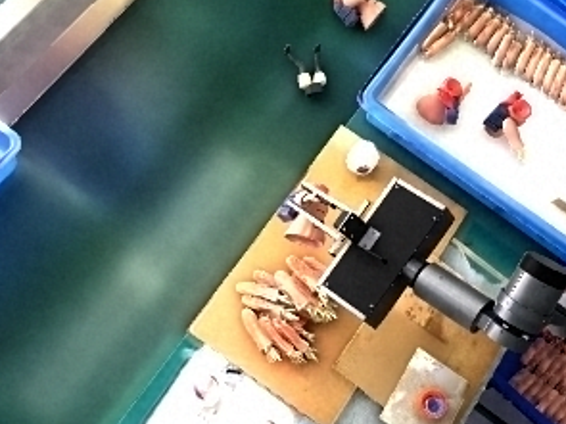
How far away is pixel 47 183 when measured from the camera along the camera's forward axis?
123.4 centimetres

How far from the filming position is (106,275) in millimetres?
1204

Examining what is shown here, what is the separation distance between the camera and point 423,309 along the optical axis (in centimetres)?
125.8

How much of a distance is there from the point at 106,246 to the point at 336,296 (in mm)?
382

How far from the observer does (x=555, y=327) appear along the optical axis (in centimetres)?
96.9

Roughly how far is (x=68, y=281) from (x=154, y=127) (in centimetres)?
26.7

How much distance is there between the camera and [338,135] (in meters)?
1.337

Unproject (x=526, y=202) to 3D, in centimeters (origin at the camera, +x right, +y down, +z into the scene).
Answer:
(37.8, -1.5, 134.7)

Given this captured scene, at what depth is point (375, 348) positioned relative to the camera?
122.1cm

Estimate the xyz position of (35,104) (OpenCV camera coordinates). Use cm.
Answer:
(-36.3, -15.7, 127.4)

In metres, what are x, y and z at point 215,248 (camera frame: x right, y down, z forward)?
(-0.097, 0.053, 1.251)

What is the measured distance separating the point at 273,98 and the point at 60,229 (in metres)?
0.387

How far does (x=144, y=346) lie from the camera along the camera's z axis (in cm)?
117.9

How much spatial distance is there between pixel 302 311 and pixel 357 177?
0.238 meters

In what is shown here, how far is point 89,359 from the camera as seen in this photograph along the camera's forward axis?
115.8 cm

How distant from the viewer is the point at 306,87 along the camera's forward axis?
1362 millimetres
